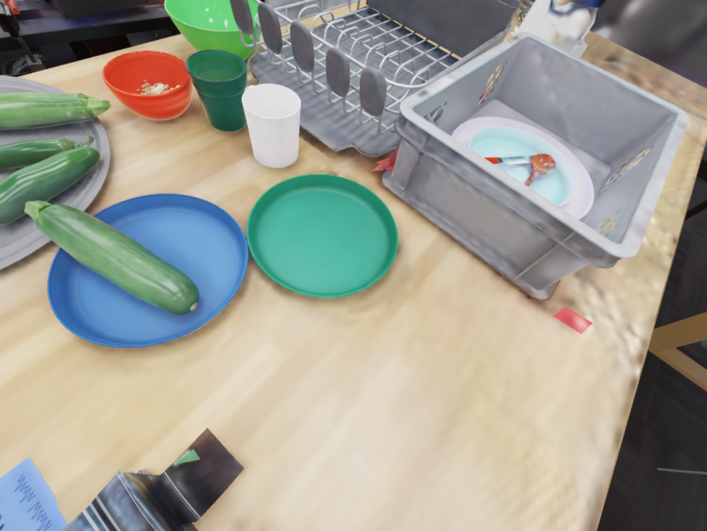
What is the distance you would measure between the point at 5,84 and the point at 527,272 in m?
0.760

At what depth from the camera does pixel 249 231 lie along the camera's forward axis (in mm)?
358

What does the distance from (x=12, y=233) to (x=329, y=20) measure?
0.600m

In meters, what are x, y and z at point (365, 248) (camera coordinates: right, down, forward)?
(0.016, -0.022, 0.393)

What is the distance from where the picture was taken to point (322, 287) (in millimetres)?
355

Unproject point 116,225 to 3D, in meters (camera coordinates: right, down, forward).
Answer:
(-0.275, -0.046, 0.353)

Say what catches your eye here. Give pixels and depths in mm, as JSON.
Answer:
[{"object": "large green zucchini", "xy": [61, 106], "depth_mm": 387}, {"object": "white mug", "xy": [270, 119], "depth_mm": 370}, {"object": "red bowl", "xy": [172, 70], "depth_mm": 463}, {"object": "grey storage bin", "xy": [506, 238], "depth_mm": 381}, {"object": "green plate", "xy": [335, 237], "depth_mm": 394}]

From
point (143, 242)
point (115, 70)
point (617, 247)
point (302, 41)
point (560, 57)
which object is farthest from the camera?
point (560, 57)

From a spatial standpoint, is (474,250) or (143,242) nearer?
(143,242)

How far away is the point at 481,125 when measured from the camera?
55.3 cm

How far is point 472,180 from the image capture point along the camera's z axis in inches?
13.69

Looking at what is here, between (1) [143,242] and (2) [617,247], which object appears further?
(1) [143,242]

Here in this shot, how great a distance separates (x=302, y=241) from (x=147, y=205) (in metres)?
0.189

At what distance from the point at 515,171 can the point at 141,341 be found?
0.573m

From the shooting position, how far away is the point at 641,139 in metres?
0.516

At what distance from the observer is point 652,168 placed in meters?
0.388

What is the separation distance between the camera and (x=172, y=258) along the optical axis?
1.132ft

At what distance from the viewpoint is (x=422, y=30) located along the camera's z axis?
1.977 ft
